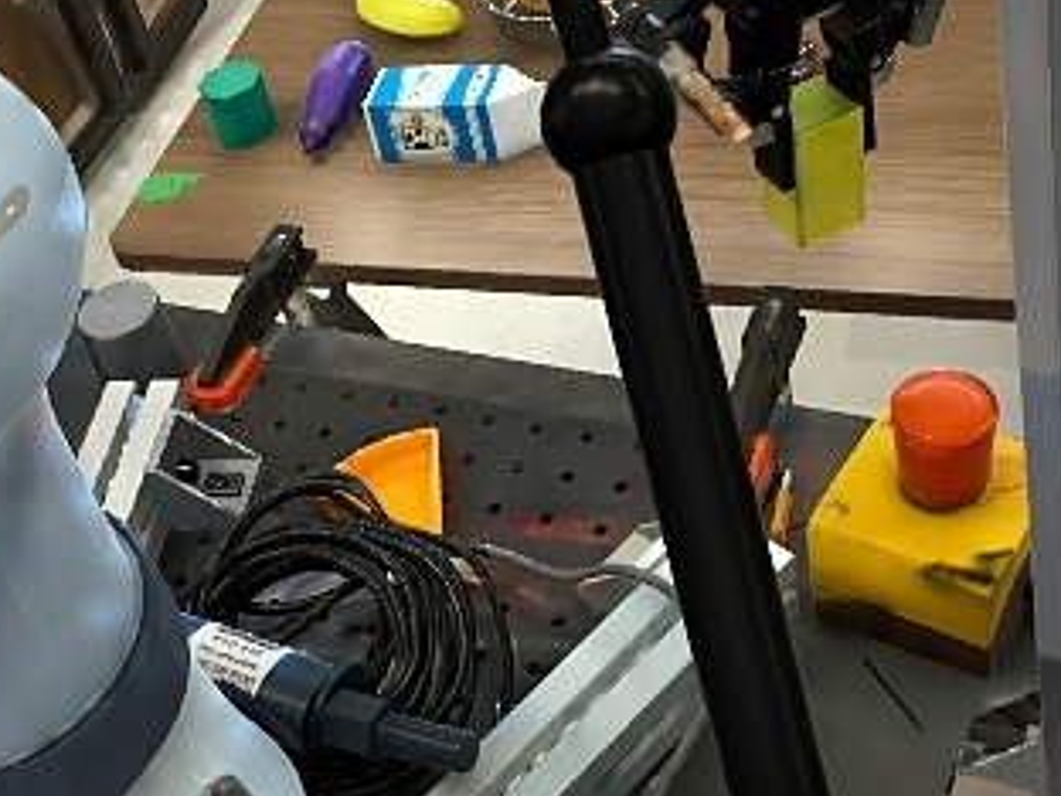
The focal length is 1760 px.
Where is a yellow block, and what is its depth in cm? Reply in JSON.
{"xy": [834, 188], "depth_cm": 70.4}
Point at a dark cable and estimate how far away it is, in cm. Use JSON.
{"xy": [280, 491], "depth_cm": 75.9}
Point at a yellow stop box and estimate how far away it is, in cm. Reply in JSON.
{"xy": [967, 586], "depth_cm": 64.5}
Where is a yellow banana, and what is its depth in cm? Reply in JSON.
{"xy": [430, 22], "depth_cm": 110.9}
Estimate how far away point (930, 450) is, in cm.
63.9
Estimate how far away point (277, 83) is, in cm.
114.0
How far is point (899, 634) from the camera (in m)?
0.690
